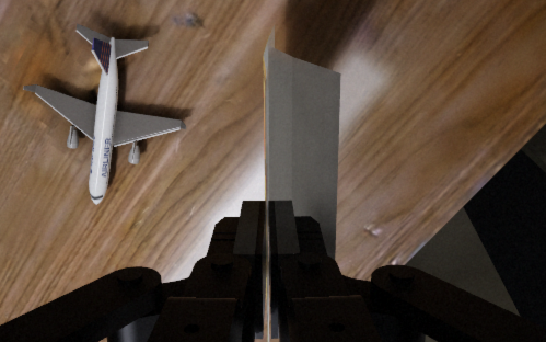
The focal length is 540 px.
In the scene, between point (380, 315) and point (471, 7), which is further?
point (471, 7)

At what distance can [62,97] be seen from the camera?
44.0cm

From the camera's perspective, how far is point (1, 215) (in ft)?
1.641

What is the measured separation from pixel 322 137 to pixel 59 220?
1.343 feet

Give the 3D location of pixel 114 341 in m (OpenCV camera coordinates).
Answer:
(-0.031, 0.034, 0.107)

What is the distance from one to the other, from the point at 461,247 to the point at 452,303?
1.366m

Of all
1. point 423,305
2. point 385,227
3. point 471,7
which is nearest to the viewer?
point 423,305

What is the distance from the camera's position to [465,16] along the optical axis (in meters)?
0.395

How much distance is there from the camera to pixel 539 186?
2.641ft

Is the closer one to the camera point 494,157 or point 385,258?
point 494,157

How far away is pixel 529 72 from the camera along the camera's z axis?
40.1 cm

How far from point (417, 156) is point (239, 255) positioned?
338mm

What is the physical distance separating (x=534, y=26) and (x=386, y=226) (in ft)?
0.615

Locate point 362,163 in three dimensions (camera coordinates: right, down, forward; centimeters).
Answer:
(7.3, -0.6, 44.0)

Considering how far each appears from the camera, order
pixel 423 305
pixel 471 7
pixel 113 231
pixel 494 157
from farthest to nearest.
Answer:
pixel 113 231 > pixel 494 157 > pixel 471 7 > pixel 423 305

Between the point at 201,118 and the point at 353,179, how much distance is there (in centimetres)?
13.4

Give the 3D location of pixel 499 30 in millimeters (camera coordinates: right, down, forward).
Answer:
(165, -102, 395)

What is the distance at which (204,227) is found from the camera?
477 millimetres

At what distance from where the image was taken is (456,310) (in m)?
0.098

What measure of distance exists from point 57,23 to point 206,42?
0.122 m

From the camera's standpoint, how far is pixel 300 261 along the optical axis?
0.370 feet

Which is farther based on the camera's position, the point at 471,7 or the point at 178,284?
the point at 471,7

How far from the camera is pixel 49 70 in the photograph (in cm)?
44.9
